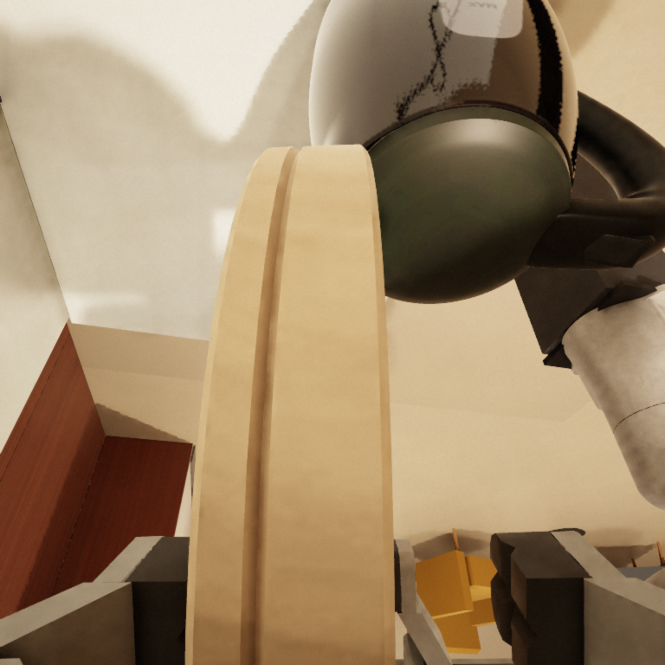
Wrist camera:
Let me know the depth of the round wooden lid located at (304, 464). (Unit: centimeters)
4.1 cm
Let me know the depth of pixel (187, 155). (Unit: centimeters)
42.3 cm
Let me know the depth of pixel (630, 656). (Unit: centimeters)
6.1 cm
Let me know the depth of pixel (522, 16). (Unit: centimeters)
20.5 cm
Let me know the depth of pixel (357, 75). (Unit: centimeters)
21.2 cm
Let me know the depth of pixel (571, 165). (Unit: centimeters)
20.0 cm
